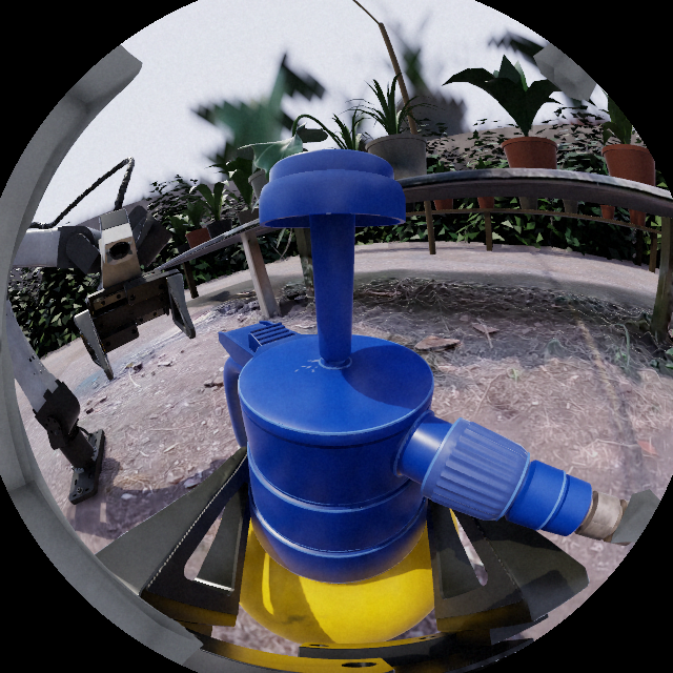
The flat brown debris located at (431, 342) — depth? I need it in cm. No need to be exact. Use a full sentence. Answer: In camera coordinates, the flat brown debris located at (431, 342) has a depth of 57 cm.
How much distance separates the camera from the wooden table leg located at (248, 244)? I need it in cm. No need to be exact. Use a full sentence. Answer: The camera sees the wooden table leg located at (248, 244) at a depth of 89 cm.
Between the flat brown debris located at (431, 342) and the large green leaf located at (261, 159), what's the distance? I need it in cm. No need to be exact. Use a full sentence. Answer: In the real scene, the flat brown debris located at (431, 342) and the large green leaf located at (261, 159) are separated by 57 cm, point to point.
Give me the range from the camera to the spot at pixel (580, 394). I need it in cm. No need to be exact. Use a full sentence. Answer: The spot at pixel (580, 394) is at a depth of 31 cm.
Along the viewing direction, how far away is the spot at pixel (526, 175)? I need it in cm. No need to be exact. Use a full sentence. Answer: The spot at pixel (526, 175) sits 30 cm from the camera.
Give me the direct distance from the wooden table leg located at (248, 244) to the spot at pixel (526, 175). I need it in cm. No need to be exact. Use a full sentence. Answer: The straight-line distance between the wooden table leg located at (248, 244) and the spot at pixel (526, 175) is 91 cm.
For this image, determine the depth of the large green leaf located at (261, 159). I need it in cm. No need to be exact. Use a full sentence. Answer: The estimated depth of the large green leaf located at (261, 159) from the camera is 42 cm.
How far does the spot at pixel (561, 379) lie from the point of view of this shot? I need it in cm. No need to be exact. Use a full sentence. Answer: The camera is separated from the spot at pixel (561, 379) by 36 cm.
